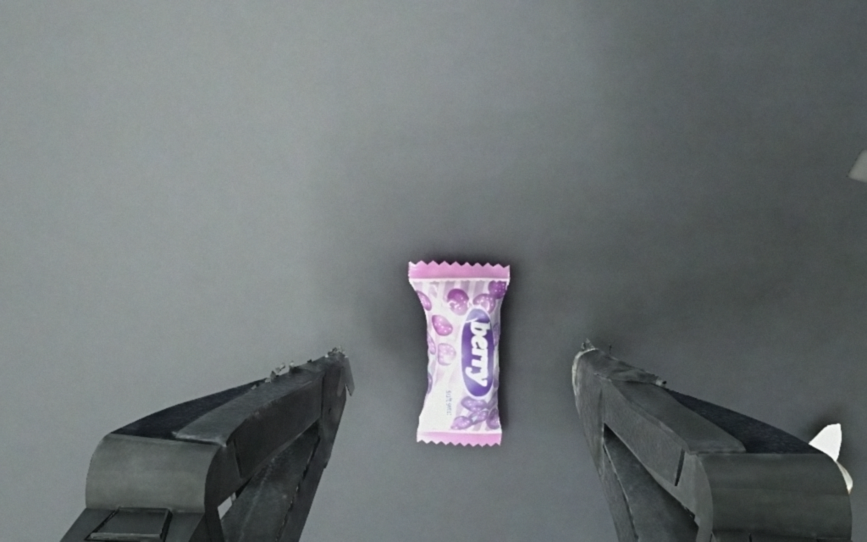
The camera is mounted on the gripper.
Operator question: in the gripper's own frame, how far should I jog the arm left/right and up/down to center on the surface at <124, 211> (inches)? 3.8 inches left / 1.3 inches up
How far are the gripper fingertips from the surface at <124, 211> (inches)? about 4.1 inches
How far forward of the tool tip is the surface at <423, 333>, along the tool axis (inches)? about 0.6 inches
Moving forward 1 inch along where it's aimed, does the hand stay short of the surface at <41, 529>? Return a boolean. false
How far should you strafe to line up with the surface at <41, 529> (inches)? 6.2 inches left
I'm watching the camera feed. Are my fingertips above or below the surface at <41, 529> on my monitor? above
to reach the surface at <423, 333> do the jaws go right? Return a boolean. false
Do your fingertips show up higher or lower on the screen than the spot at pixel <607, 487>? higher
